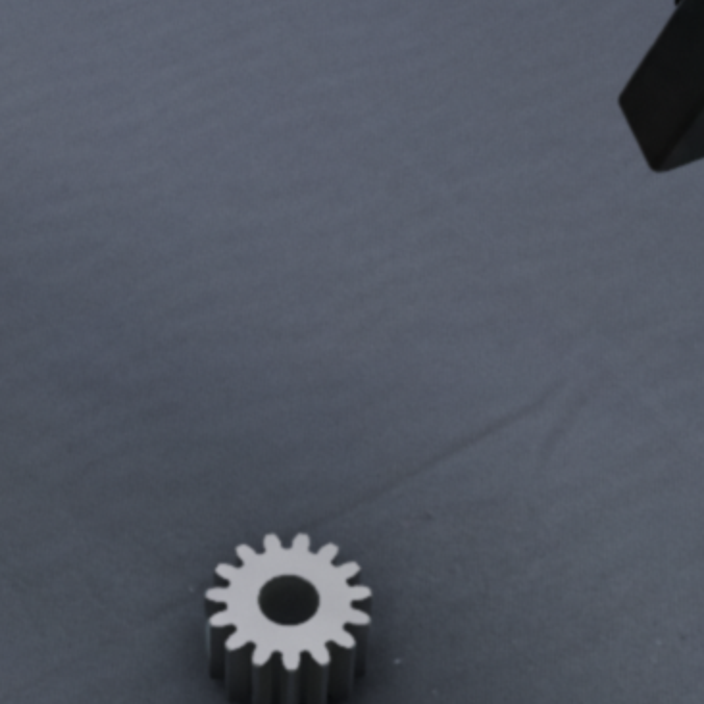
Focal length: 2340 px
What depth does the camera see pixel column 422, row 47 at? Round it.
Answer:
Pixel column 422, row 47 sits about 76 cm away.
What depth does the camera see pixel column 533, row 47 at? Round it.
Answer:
Pixel column 533, row 47 sits about 76 cm away.
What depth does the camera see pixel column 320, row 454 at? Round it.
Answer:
Pixel column 320, row 454 sits about 65 cm away.
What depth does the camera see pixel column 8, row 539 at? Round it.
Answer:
Pixel column 8, row 539 sits about 63 cm away.
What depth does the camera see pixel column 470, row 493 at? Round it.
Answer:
Pixel column 470, row 493 sits about 64 cm away.
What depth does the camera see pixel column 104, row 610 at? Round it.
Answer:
Pixel column 104, row 610 sits about 61 cm away.
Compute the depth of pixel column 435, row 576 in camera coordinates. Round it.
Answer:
I'd say 62 cm.
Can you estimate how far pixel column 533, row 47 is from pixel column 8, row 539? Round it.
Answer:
Close to 25 cm.
